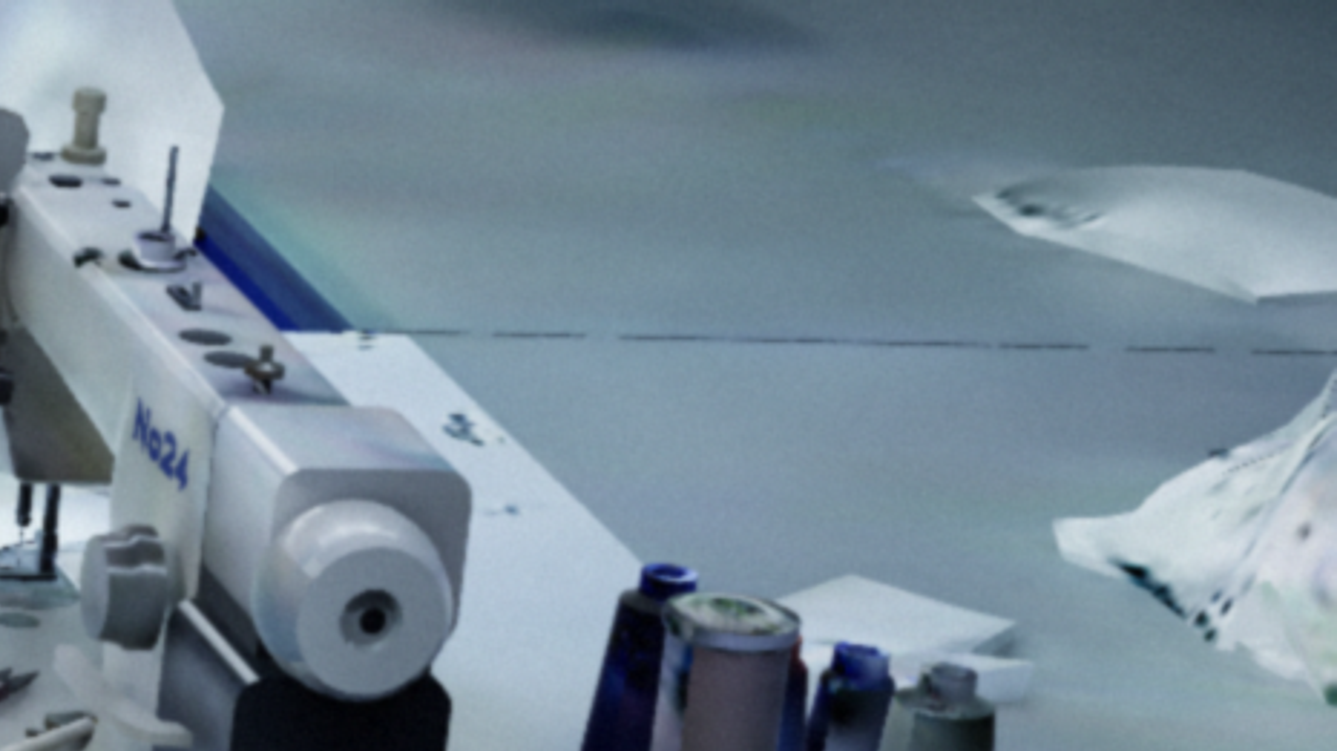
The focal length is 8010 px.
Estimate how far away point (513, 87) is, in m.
5.002
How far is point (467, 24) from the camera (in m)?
5.147
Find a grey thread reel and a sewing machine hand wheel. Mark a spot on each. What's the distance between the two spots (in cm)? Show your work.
Grey thread reel: pixel (743, 651), depth ≈ 354.1 cm
Sewing machine hand wheel: pixel (378, 631), depth ≈ 340.4 cm
Gap across the image ≈ 16.4 cm
Depth gap = 354.1 − 340.4 = 13.7 cm
Straight-line distance = √(gap across the image² + depth gap²) = √(16.4² + 13.7²) = 21.4 cm
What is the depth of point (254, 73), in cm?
496.6
